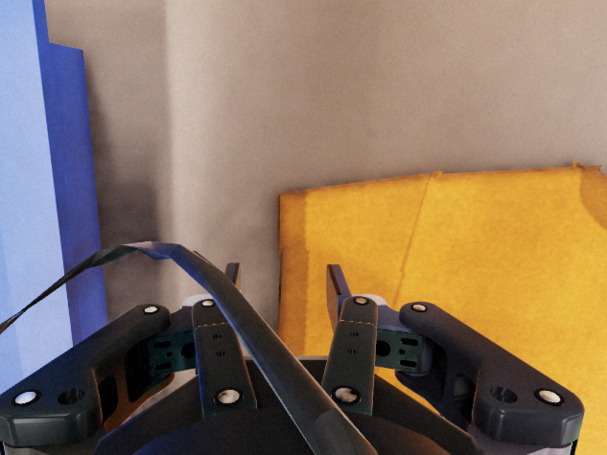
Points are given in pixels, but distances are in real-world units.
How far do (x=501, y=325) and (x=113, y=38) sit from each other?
24.7 cm

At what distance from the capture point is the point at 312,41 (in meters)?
0.204

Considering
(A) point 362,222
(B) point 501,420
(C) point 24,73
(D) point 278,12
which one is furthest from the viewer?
(A) point 362,222

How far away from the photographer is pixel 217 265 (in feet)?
0.769

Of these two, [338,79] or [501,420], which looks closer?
[501,420]

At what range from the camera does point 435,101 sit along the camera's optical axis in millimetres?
215

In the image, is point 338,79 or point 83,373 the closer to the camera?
point 83,373

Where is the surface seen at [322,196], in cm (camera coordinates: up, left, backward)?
(1.5, -0.9, -22.1)

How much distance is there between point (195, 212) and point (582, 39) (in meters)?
0.202

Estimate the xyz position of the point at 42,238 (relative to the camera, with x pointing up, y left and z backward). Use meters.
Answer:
(-0.004, 0.096, -0.156)

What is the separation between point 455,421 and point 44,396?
110 mm

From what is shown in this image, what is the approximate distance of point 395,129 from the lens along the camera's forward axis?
0.218 metres

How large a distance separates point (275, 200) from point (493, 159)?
111 mm

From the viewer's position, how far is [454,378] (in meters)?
0.129

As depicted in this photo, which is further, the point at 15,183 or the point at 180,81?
the point at 180,81

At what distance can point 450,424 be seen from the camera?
99 mm

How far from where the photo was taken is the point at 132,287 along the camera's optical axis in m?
0.236

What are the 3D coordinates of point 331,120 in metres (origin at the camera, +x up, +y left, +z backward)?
(0.053, -0.013, -0.215)

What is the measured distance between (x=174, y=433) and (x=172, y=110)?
0.177 metres

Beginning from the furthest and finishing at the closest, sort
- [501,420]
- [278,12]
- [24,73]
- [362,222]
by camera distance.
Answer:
[362,222] > [278,12] > [24,73] > [501,420]

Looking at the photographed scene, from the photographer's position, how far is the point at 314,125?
215mm

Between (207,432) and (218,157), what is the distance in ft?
0.566

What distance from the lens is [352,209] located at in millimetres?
223
